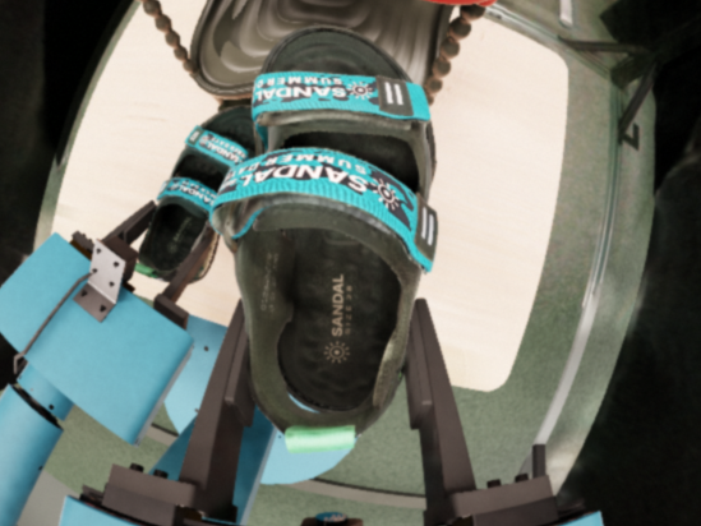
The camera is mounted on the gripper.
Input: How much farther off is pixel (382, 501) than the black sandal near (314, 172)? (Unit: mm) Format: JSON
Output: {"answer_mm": 950}
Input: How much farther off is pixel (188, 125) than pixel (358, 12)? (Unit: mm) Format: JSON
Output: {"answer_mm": 137}
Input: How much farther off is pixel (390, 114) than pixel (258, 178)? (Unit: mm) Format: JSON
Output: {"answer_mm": 26}
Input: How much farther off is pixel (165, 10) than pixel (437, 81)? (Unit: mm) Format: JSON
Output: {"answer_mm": 164}
